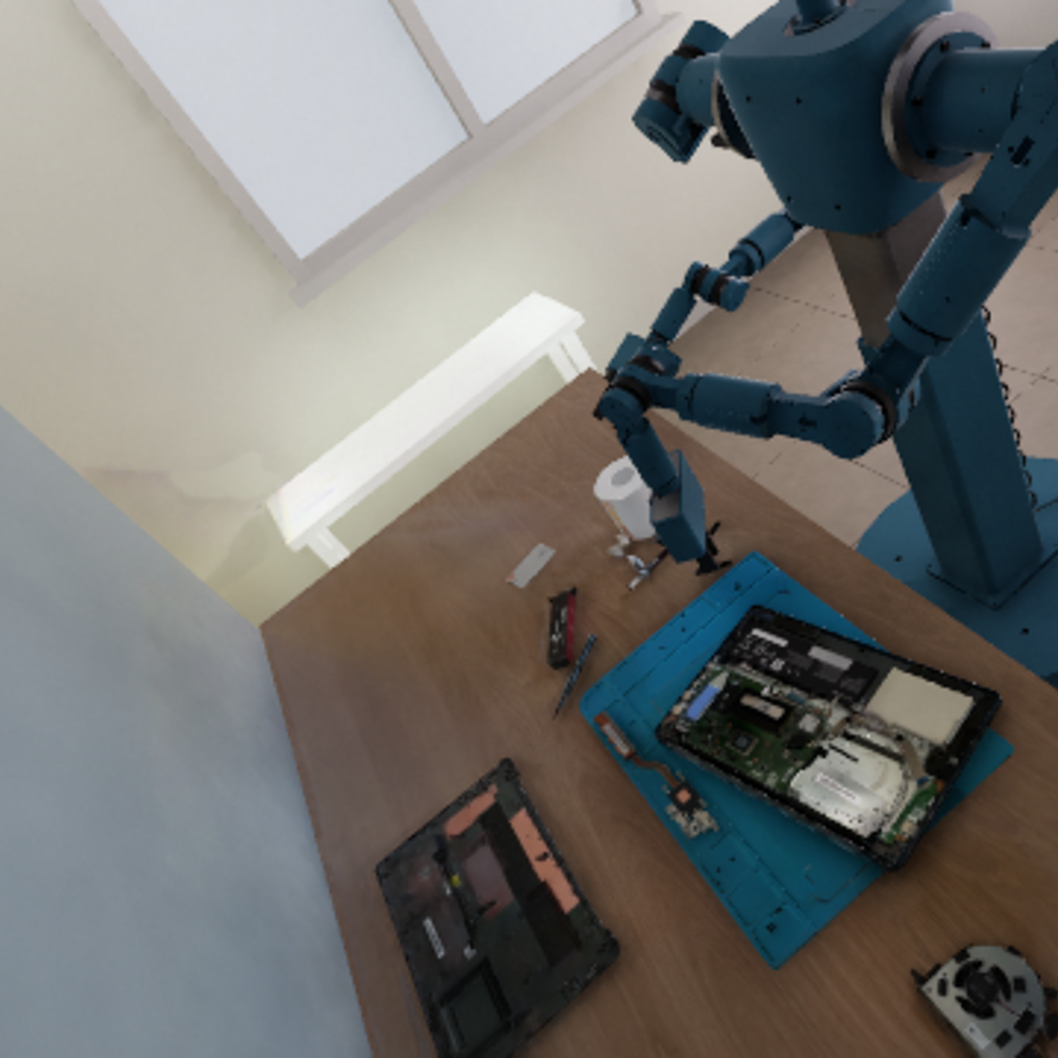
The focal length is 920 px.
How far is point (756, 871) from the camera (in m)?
1.022
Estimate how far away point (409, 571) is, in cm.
175.5
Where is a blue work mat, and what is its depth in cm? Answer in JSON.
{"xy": [789, 856], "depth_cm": 101.7}
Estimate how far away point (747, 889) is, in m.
1.013
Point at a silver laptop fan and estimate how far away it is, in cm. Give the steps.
Position in the image: (991, 1015)
Opposite edges: (952, 1033), (1028, 965)
Size in pixels = sqrt((1028 - 952)^2 + (1033 - 965)^2) = 102 px
Real size ≈ 9.1 cm
Distance from the camera = focal length * real size / size in pixels = 920 * 9.1 / 102 = 82.1 cm
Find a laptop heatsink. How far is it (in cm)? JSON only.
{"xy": [695, 809], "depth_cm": 110.6}
